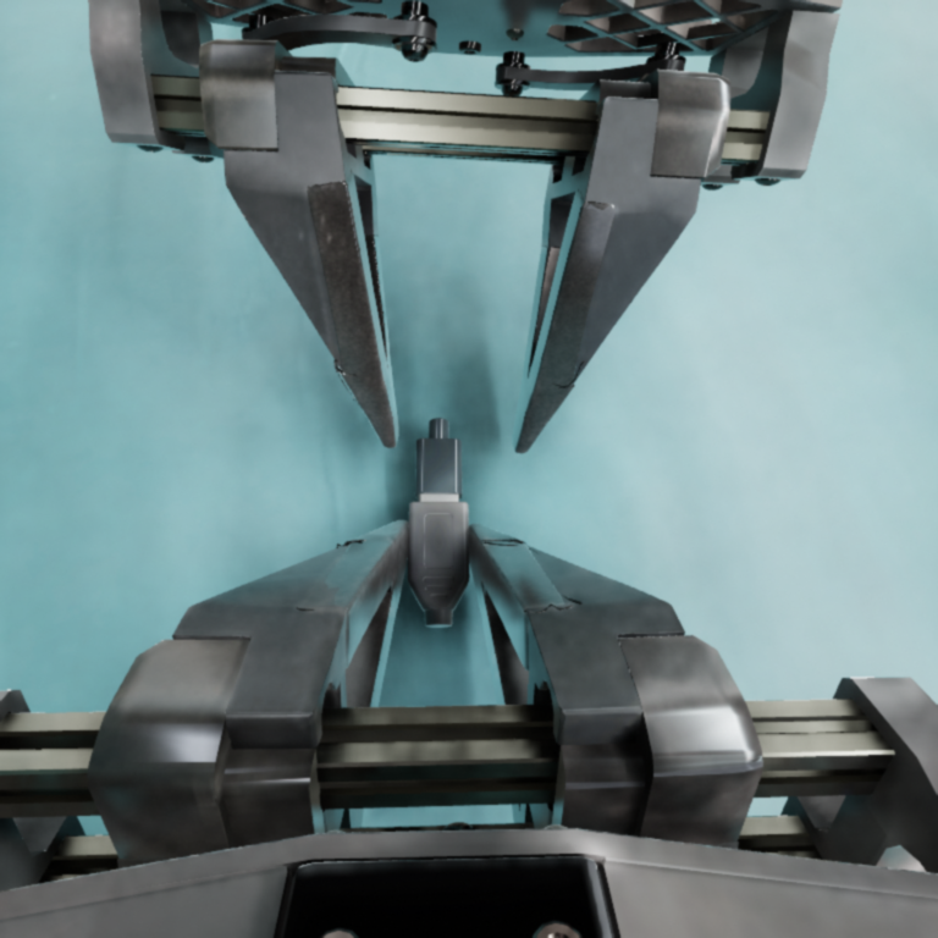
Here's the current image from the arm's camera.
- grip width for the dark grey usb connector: 1.7 centimetres
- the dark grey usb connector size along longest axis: 3.5 centimetres
